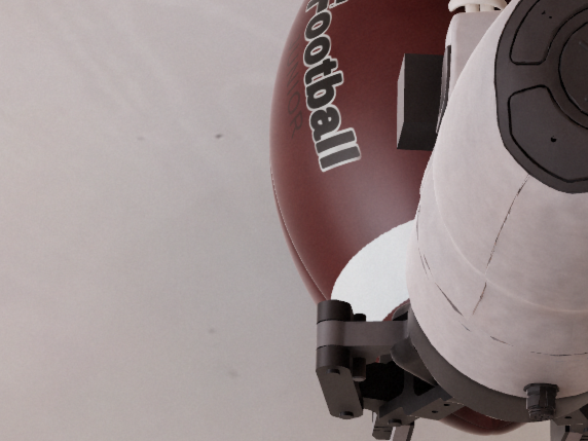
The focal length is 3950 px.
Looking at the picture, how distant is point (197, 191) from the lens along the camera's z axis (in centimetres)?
165.8

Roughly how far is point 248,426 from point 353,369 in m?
0.209

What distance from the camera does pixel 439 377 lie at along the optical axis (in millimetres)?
1336

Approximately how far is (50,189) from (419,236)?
1.377 ft

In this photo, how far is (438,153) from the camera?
47.56 inches

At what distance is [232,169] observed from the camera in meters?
1.666

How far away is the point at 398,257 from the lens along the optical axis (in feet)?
4.744

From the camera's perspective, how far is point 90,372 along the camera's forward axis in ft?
5.239

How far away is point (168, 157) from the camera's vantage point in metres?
1.669

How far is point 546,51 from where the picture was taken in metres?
1.148

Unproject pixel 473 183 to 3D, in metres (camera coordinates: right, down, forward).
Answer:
(0.053, -0.011, 1.176)

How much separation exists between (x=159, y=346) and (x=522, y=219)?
460 millimetres

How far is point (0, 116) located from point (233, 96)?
10.0cm

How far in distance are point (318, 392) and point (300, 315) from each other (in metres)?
0.040

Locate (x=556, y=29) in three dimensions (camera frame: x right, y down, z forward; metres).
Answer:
(0.076, -0.056, 1.150)

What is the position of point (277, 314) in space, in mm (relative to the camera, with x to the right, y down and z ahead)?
(-7, 38, 1618)

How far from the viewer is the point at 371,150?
1.457 m

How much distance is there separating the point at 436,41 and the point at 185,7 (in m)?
0.276
